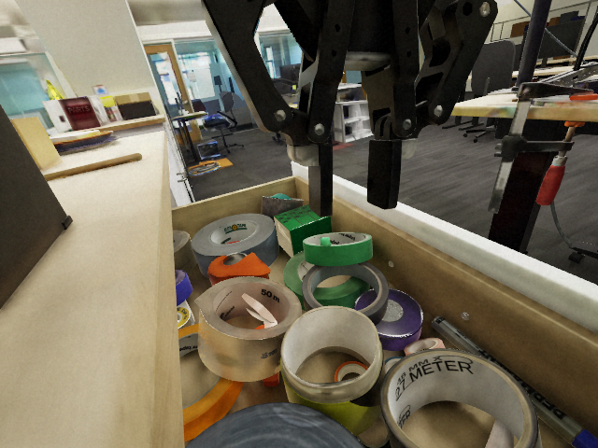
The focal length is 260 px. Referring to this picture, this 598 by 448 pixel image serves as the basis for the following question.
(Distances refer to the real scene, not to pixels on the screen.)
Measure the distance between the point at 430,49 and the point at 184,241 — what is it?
408mm

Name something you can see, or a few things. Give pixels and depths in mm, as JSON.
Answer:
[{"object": "dark tape roll", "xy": [368, 276], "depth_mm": 314}, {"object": "packing tape", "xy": [218, 336], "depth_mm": 224}, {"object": "black tape roll", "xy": [451, 377], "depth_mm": 207}, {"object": "green tape roll", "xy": [324, 248], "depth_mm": 310}]

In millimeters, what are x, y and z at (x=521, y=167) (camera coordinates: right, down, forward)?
(502, -127, 589)

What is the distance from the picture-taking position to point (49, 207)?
0.241m

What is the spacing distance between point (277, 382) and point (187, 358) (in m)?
0.112

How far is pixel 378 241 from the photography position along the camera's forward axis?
1.138 ft

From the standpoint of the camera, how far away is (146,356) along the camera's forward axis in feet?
0.376

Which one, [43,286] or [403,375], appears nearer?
[43,286]

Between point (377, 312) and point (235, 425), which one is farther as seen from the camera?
point (377, 312)

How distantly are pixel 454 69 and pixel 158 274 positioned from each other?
0.671ft

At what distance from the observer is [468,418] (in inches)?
8.19

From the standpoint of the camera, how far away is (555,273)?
193 millimetres

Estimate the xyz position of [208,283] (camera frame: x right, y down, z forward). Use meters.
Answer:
(-0.139, 0.092, 0.404)

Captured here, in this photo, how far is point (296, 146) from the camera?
126 millimetres

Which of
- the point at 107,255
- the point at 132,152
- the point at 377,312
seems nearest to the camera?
the point at 107,255

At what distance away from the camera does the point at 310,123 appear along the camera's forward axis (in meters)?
0.119

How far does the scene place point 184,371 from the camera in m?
0.276

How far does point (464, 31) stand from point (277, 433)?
0.833 feet
